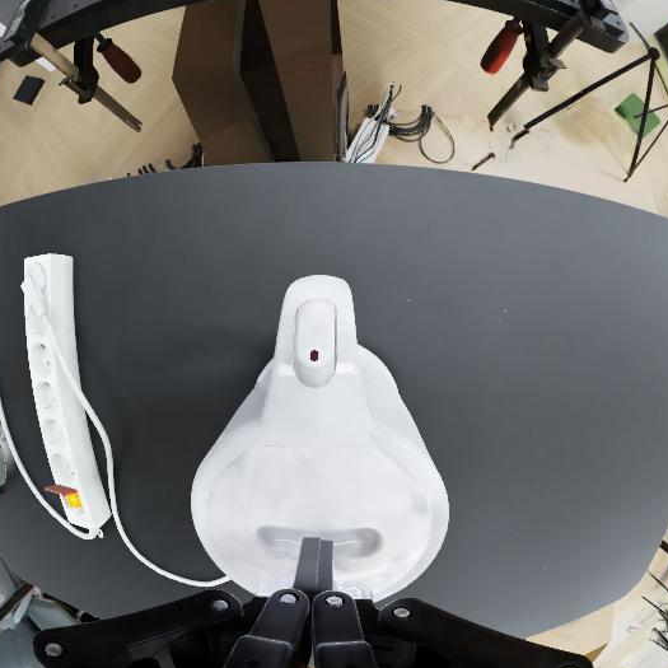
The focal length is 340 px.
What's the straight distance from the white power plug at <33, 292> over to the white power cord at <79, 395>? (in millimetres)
116 mm
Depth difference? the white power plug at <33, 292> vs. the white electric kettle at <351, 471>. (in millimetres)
114 mm
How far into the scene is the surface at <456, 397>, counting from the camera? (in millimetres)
316 mm
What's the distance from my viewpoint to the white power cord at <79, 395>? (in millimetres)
254 mm
